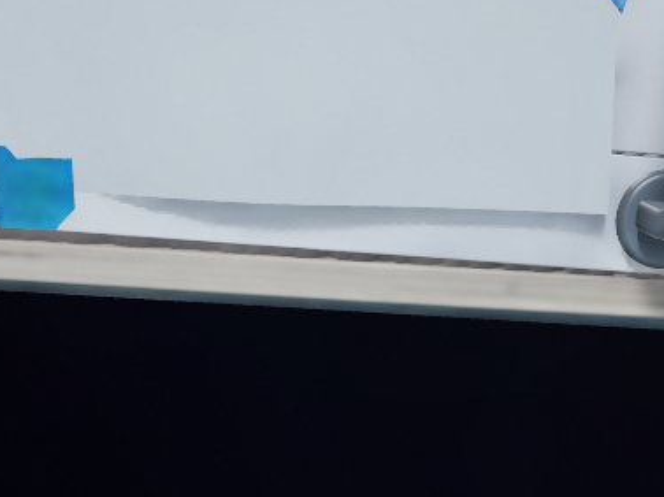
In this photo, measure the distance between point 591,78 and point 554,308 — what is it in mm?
66

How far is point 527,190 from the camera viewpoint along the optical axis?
3.117 feet

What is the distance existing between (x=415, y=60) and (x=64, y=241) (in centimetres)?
10.8

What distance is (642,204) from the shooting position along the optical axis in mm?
962

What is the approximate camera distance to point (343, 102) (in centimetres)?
92.7

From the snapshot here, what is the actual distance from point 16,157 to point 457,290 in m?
0.133

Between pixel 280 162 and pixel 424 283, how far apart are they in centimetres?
5.9

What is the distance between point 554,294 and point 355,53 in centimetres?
9.4

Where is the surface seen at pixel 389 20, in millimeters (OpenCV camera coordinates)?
(15, -62, 929)

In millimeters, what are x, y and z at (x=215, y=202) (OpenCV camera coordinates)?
(-31, -12, 925)

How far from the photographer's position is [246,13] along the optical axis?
91.5 centimetres

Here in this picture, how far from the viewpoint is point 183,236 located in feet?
3.032

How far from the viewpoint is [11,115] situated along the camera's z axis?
901 mm

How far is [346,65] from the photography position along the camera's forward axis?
927 millimetres

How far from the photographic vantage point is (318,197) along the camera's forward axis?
928 millimetres

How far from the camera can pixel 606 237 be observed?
966 millimetres

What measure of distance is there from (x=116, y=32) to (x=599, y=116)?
141 millimetres

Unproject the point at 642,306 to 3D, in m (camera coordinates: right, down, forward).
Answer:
(0.088, 0.016, 0.974)
